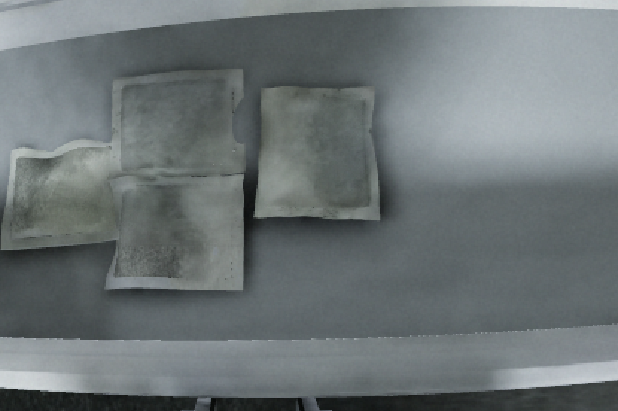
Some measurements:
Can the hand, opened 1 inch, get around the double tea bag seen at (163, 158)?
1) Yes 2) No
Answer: 2) No
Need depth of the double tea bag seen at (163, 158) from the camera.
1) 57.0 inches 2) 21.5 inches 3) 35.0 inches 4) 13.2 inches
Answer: 4) 13.2 inches
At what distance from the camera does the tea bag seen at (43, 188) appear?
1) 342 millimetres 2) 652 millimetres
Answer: 1) 342 millimetres
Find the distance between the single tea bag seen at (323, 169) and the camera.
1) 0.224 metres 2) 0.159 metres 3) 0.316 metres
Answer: 3) 0.316 metres
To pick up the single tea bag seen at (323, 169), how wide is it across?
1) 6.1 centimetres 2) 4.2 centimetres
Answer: 1) 6.1 centimetres
